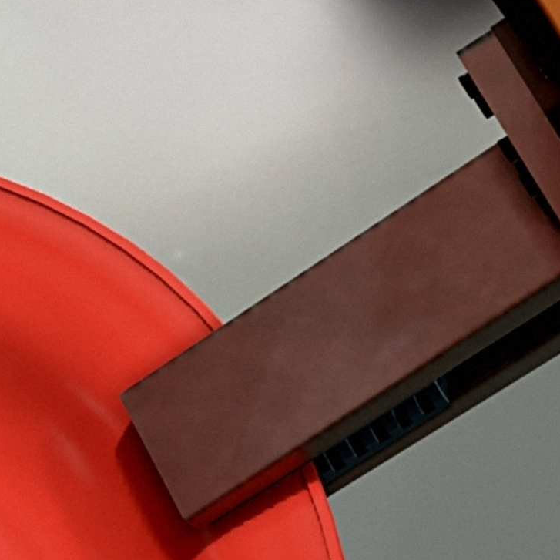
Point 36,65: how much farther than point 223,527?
60.6 centimetres
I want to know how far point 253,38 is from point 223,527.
62.6 centimetres
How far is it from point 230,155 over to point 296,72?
4.1 centimetres
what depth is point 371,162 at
105.4 centimetres
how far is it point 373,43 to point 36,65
11.7 centimetres
